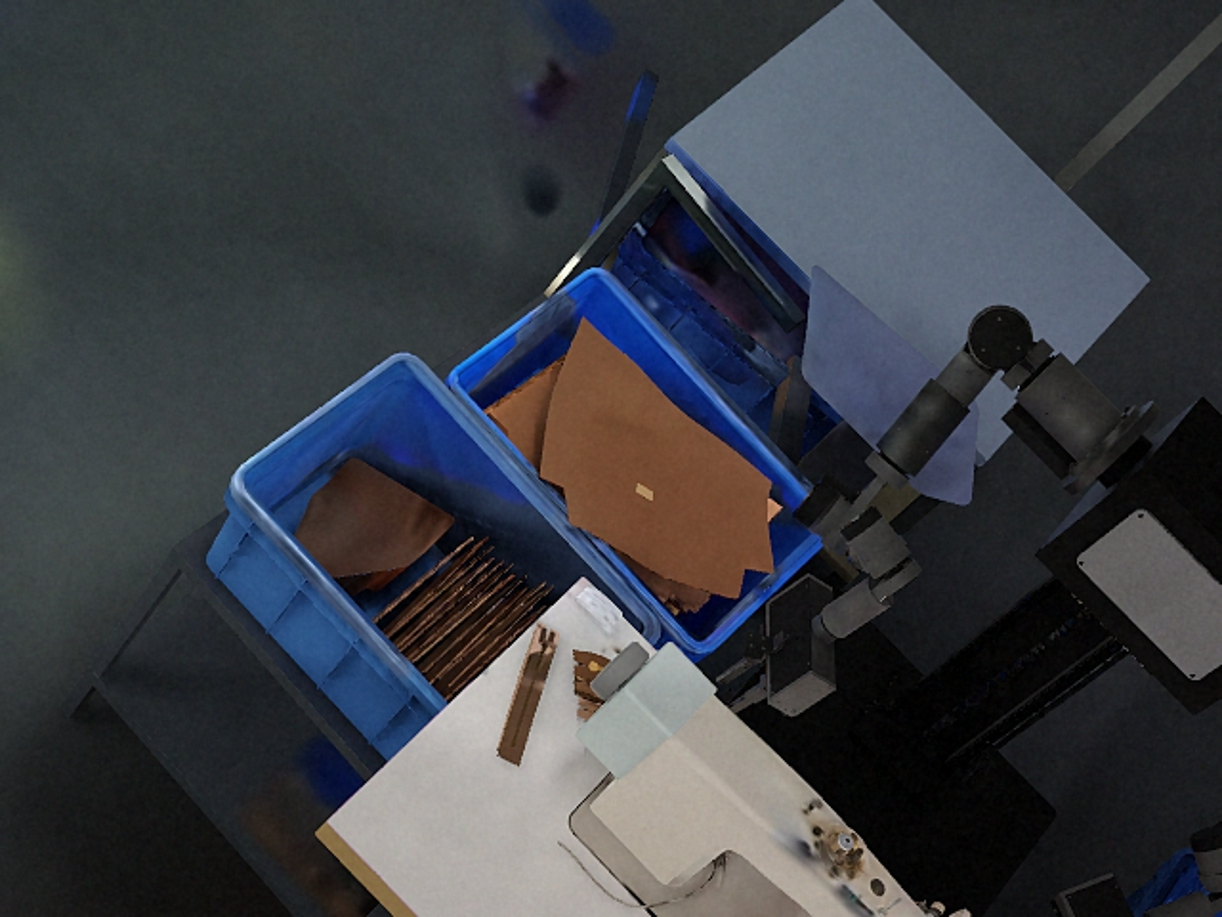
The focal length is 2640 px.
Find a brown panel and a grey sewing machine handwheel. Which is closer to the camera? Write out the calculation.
Brown panel: at (615, 444), depth ≈ 363.3 cm
Grey sewing machine handwheel: at (617, 677), depth ≈ 309.3 cm
Compare the depths: 309.3 < 363.3
Closer: grey sewing machine handwheel
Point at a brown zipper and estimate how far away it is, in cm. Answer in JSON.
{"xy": [533, 667], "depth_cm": 327.2}
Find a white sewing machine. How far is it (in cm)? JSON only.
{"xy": [783, 860], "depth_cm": 307.1}
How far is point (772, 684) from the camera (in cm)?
321.9
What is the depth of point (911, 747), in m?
4.028
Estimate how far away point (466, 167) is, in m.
4.741
